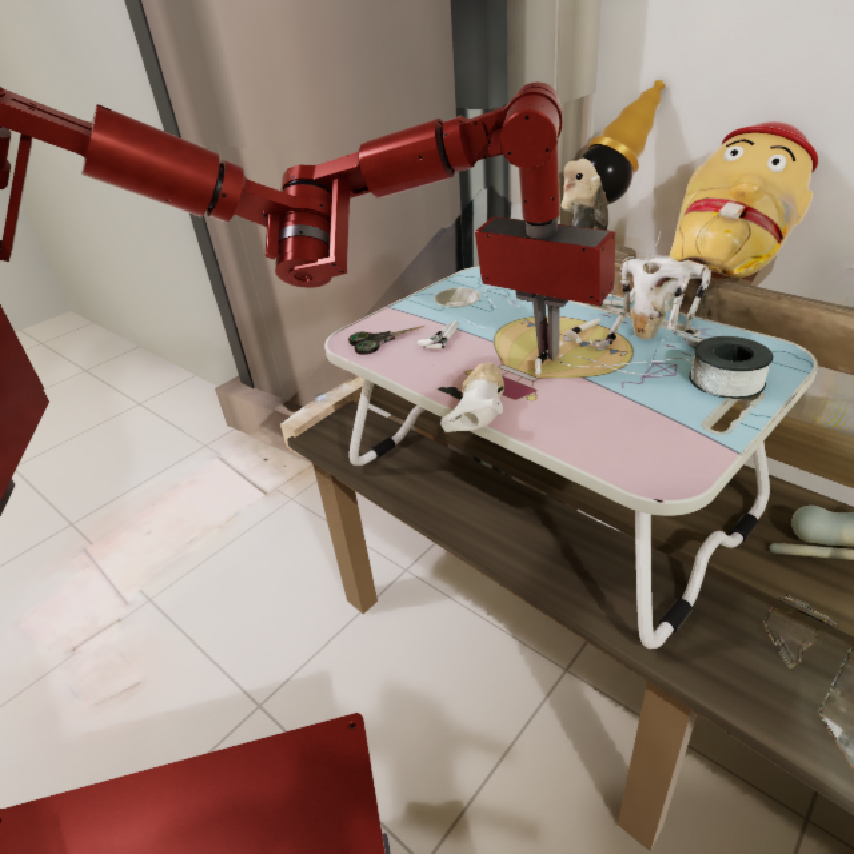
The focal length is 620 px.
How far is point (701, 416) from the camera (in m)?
0.72
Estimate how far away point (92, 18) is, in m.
1.73
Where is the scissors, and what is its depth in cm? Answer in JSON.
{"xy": [386, 338], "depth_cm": 93.6}
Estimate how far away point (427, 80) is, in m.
1.14
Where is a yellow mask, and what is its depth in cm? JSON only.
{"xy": [719, 227], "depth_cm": 87.5}
